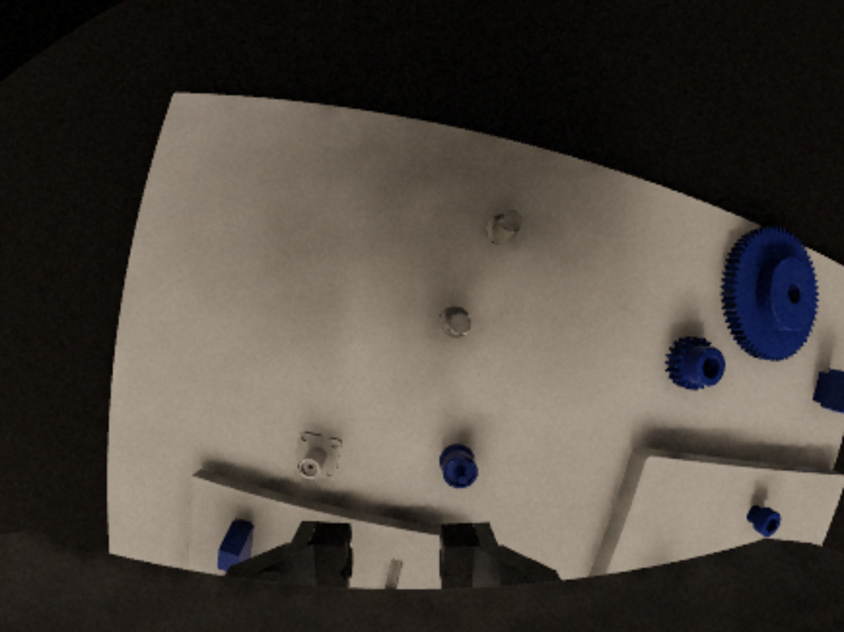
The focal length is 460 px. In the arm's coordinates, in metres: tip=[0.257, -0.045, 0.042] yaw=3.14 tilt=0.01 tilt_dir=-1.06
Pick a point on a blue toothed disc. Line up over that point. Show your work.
Blue toothed disc: at (753, 277)
Spot straight below the gripper: (399, 483)
Gap right in the picture ≈ 0.157 m
Gap up in the picture ≈ 0.086 m
Picture right, in the arm's axes = (cos(yaw), sin(yaw)) = (cos(3.14), sin(3.14)) = (-1.000, 0.002)
Picture up, in the arm's axes = (-sin(yaw), cos(yaw)) = (-0.002, -1.000)
Move = gap right * picture right + gap up * picture up = 0.157 * (-1.000, 0.002) + 0.086 * (-0.002, -1.000) = (-0.157, -0.086) m
Target = tip + move = (0.257, -0.045) + (-0.157, -0.086) = (0.100, -0.131) m
Length of the move = sqrt((-0.157)^2 + (-0.086)^2) = 0.179 m
Already lined up (within 0.02 m)? 0.179 >= 0.02, so no
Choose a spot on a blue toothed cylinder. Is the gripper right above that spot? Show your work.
Blue toothed cylinder: at (685, 356)
Spot straight below the gripper: (399, 483)
Gap right in the picture ≈ 0.117 m
Gap up in the picture ≈ 0.051 m
Picture right, in the arm's axes = (cos(yaw), sin(yaw)) = (cos(3.14), sin(3.14)) = (-1.000, 0.002)
Picture up, in the arm's axes = (-sin(yaw), cos(yaw)) = (-0.002, -1.000)
Move = gap right * picture right + gap up * picture up = 0.117 * (-1.000, 0.002) + 0.051 * (-0.002, -1.000) = (-0.117, -0.051) m
Target = tip + move = (0.257, -0.045) + (-0.117, -0.051) = (0.140, -0.096) m
Length of the move = sqrt((-0.117)^2 + (-0.051)^2) = 0.128 m
Lined up (within 0.02 m)? 0.128 >= 0.02, so no
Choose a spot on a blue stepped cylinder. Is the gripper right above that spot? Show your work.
Blue stepped cylinder: at (457, 467)
Spot straight below the gripper: (399, 483)
Gap right in the picture ≈ 0.022 m
Gap up in the picture ≈ 0.012 m
Picture right, in the arm's axes = (cos(yaw), sin(yaw)) = (cos(3.14), sin(3.14)) = (-1.000, 0.002)
Picture up, in the arm's axes = (-sin(yaw), cos(yaw)) = (-0.002, -1.000)
Move = gap right * picture right + gap up * picture up = 0.022 * (-1.000, 0.002) + 0.012 * (-0.002, -1.000) = (-0.022, -0.012) m
Target = tip + move = (0.257, -0.045) + (-0.022, -0.012) = (0.235, -0.057) m
Length of the move = sqrt((-0.022)^2 + (-0.012)^2) = 0.025 m
Lined up (within 0.02 m)? 0.025 >= 0.02, so no
